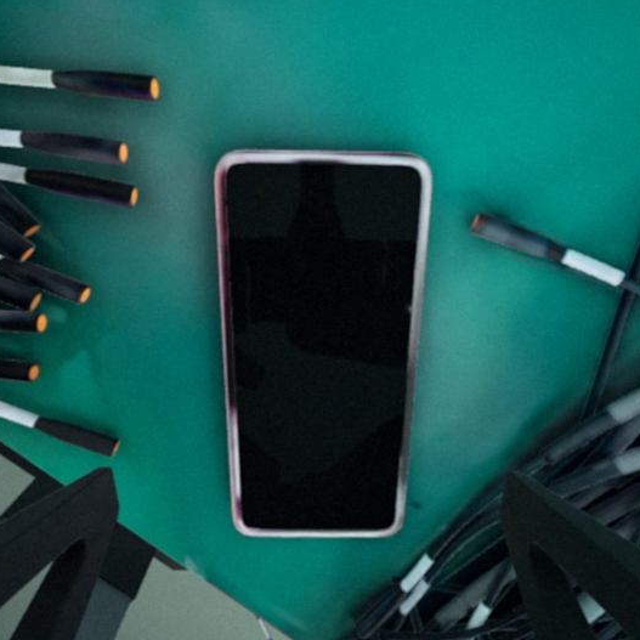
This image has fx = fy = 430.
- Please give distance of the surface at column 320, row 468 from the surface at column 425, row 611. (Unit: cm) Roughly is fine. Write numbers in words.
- eleven centimetres
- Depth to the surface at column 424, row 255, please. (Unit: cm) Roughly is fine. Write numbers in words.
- sixteen centimetres
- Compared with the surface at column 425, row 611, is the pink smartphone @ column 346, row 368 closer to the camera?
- yes
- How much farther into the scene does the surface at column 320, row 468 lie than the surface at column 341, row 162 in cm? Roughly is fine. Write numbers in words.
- four centimetres
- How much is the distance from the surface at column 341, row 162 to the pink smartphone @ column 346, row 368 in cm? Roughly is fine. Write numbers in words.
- eight centimetres
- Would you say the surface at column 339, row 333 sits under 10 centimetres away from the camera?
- no
